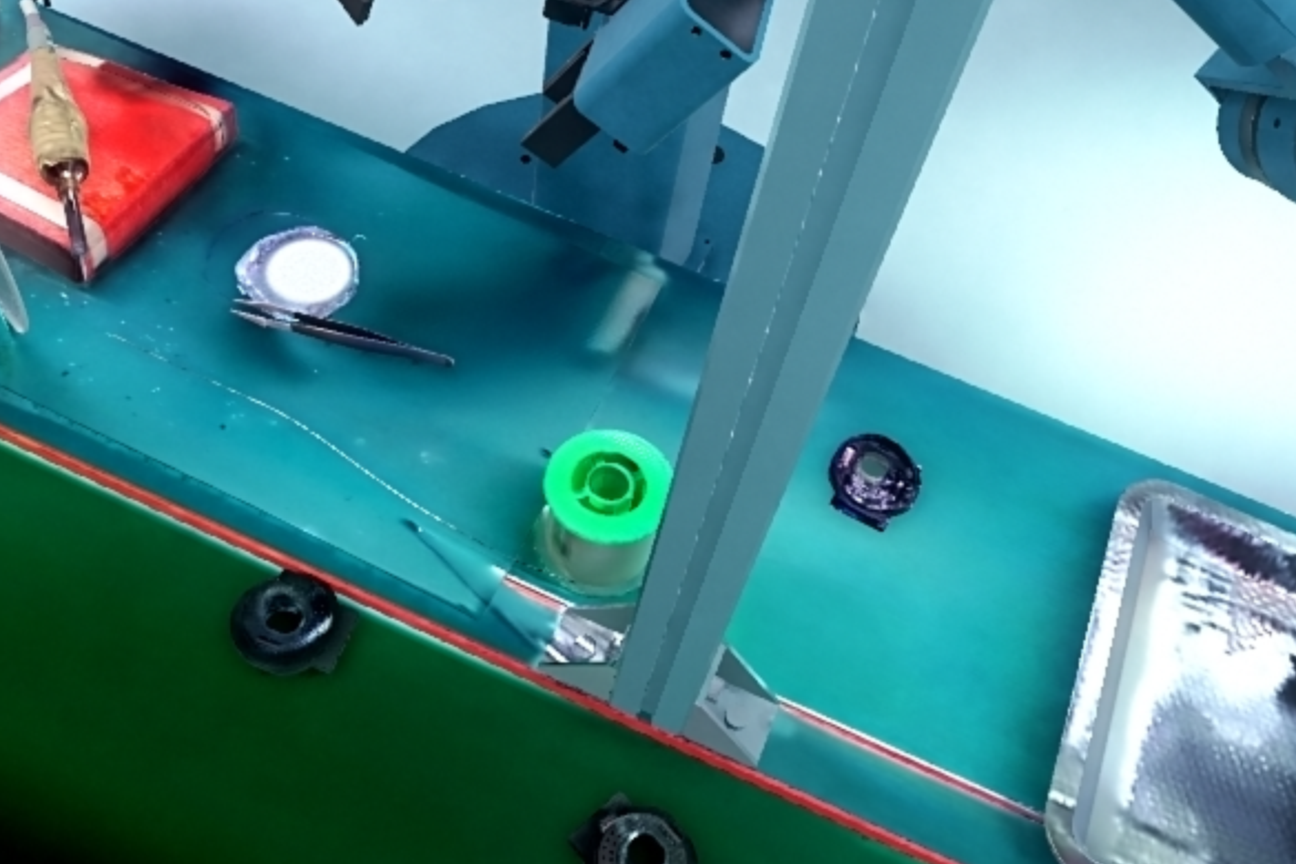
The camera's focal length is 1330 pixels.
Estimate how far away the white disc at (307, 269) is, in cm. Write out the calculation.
Actual size: about 6.8 cm
Edges: (245, 254), (358, 282)
Apparent size = sqrt((358 - 245)^2 + (282 - 254)^2) = 116 px
Distance = focal length * actual size / apparent size = 1330 * 6.8 / 116 = 78.0 cm
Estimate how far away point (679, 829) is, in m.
0.612
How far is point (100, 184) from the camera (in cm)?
75.6
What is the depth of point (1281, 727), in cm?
68.4
